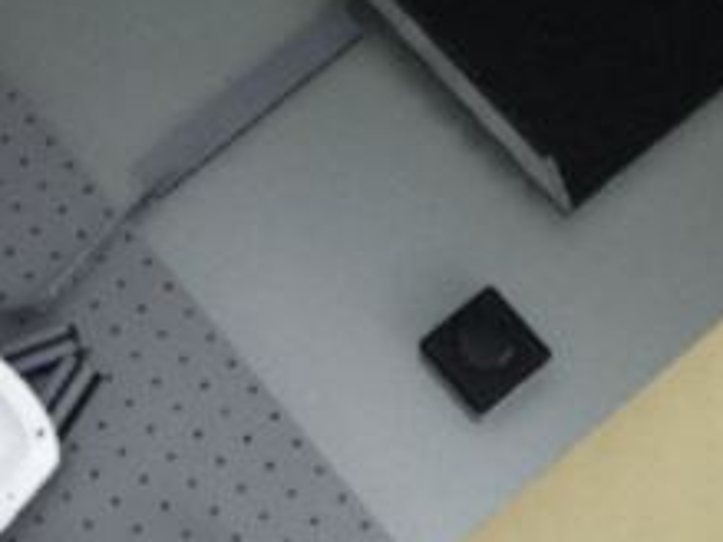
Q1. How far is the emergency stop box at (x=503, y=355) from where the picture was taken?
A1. 93.8 cm

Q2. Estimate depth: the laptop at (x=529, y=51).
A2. 108.4 cm

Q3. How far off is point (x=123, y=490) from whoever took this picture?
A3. 99.0 cm

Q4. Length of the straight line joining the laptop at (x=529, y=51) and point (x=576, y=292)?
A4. 22.2 cm

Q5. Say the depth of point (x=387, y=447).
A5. 100.5 cm

